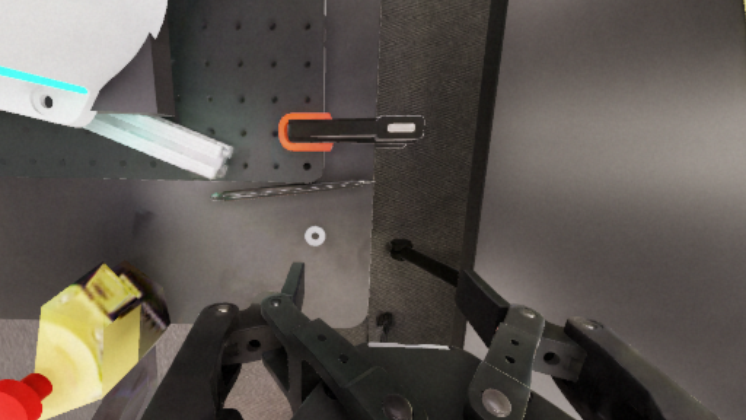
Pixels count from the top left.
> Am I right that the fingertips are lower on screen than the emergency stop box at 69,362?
no
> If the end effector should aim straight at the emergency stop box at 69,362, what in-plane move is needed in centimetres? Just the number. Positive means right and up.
[-22.3, -8.4]
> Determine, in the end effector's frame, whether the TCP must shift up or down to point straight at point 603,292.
down
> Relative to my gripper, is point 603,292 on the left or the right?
right
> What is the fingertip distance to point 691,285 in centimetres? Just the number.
33.9
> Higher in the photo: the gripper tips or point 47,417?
the gripper tips
